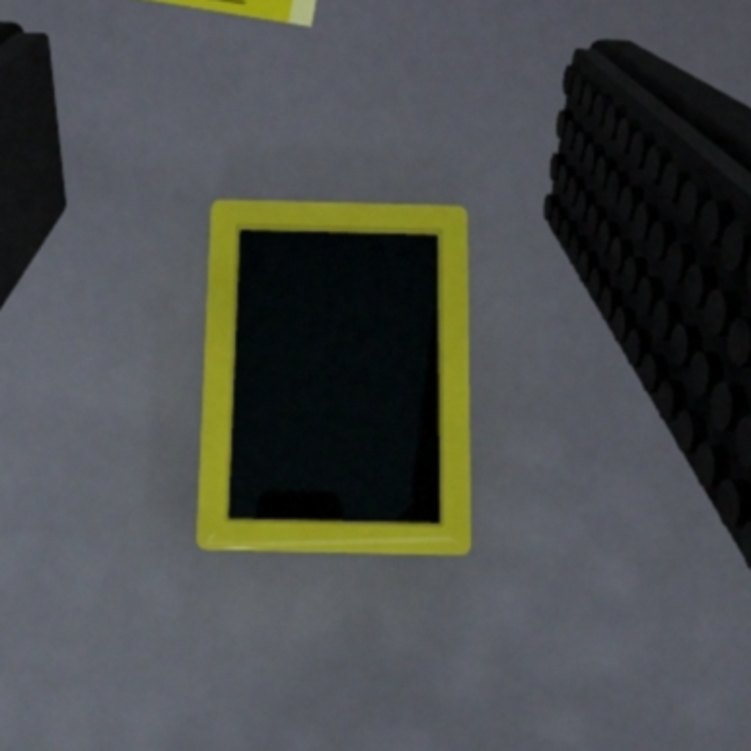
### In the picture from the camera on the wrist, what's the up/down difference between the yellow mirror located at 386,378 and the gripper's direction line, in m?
down 0.043

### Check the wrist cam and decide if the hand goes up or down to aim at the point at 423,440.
down

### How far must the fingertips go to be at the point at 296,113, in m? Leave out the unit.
0.050

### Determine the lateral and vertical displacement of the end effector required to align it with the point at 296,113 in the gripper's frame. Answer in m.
left 0.002, down 0.013

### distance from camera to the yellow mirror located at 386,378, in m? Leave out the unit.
0.141

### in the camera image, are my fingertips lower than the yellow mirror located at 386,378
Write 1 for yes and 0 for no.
0

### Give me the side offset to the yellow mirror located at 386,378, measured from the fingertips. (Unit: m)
right 0.012

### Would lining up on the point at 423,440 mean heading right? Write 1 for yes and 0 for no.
1

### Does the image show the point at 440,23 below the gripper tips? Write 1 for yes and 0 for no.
0

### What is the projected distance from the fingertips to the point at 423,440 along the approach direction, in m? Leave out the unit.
0.007

